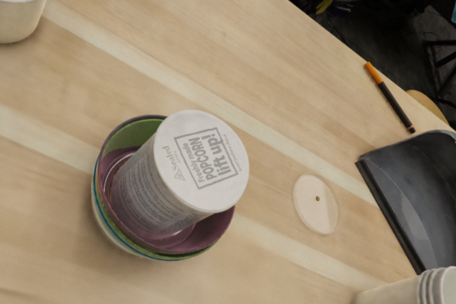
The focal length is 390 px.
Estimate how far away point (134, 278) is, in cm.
33.0
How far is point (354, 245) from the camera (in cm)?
50.0
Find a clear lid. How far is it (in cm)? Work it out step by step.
Position in the image: (325, 220)
Edge pixels: (303, 174), (332, 232)
Size in pixels = √((332 − 303)² + (232 − 174)²) = 65 px
True size ≈ 7.9 cm
Distance = focal length × true size / size in pixels = 390 × 7.9 / 65 = 47.4 cm
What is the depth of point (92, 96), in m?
0.369
